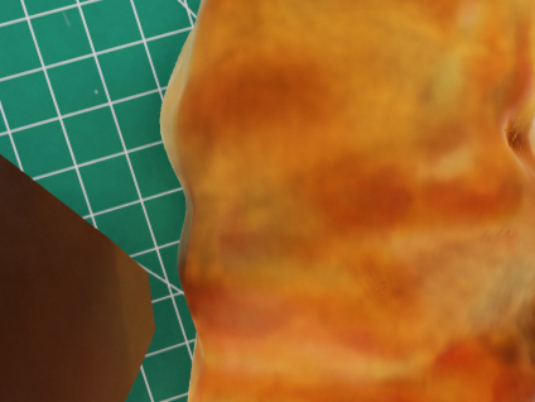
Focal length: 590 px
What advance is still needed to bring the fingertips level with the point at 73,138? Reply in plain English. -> Measured along the approach axis, the fingertips are short of the point at 73,138 by 28 millimetres.
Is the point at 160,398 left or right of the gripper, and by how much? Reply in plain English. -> The left/right displacement of the point at 160,398 relative to the tool tip is 39 millimetres left.
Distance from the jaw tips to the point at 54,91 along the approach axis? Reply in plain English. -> Looking down the gripper's axis, the fingertips are behind the point at 54,91 by 31 millimetres.
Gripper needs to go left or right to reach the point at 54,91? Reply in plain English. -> To line up with the point at 54,91, the gripper must shift left.
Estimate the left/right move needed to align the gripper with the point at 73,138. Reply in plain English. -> The left/right displacement of the point at 73,138 relative to the tool tip is 55 millimetres left.
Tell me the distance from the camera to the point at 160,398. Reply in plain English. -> The point at 160,398 is at a depth of 120 millimetres.
